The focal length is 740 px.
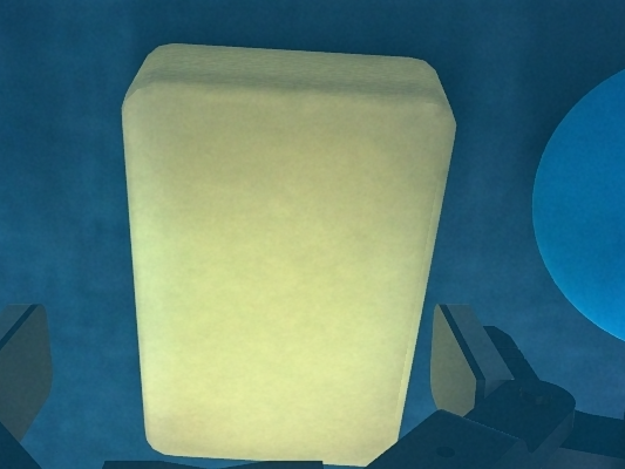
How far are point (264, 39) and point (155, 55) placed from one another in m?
0.026

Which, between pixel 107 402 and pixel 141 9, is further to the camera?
pixel 107 402

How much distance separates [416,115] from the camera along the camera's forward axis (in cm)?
15.1

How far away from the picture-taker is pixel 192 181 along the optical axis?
159 millimetres

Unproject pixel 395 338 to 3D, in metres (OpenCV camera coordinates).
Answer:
(0.020, 0.026, 0.183)

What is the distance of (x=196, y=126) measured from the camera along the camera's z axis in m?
0.152

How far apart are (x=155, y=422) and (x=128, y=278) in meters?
0.041

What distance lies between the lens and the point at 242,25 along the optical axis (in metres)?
0.170

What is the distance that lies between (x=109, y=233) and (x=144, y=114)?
0.194 feet

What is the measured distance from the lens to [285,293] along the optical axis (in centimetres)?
17.5

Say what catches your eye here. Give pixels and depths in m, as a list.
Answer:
- yellow sponge [232, 272]: 0.172 m

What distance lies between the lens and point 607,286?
0.144 m

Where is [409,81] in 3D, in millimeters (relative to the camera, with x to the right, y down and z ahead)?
(21, -33, 158)

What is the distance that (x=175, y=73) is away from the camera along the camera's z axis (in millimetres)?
153

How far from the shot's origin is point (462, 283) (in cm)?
20.9

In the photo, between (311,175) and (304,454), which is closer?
(311,175)

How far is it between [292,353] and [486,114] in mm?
76

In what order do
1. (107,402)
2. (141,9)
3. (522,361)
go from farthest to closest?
1. (107,402)
2. (141,9)
3. (522,361)
